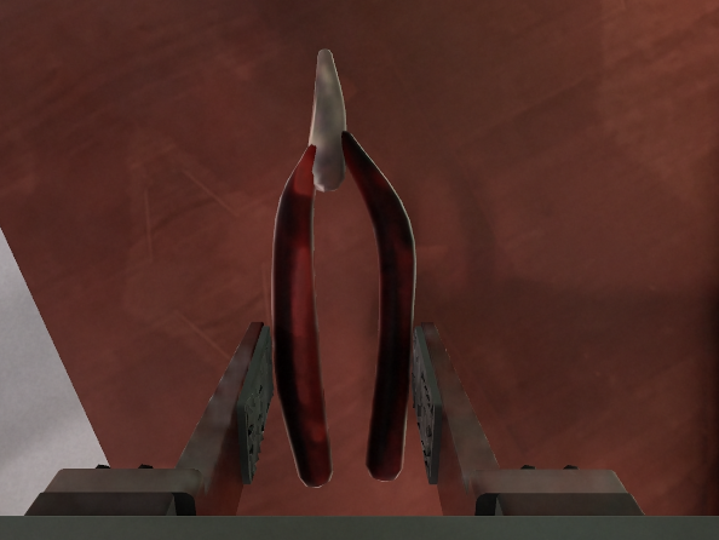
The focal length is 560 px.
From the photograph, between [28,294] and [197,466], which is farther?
[28,294]

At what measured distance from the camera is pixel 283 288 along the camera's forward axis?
0.177 metres

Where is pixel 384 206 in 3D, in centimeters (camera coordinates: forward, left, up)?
(18.2, -0.8, 2.0)

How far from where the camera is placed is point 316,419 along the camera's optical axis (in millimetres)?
173

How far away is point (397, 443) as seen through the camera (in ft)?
0.568

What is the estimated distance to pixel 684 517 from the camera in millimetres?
89

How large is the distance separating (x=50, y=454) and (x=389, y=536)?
0.747 metres

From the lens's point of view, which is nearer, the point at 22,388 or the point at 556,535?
the point at 556,535

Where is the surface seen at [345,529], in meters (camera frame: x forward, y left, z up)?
(0.086, 0.002, -0.040)

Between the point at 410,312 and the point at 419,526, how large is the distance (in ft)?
0.314

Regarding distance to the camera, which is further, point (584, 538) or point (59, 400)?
point (59, 400)

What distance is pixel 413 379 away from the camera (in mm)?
174

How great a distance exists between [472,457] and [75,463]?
0.716 m

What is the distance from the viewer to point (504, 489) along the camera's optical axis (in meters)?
0.099

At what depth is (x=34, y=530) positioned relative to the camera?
0.280 feet

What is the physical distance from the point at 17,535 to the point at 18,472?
2.431 ft

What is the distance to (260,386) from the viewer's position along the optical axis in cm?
15.6

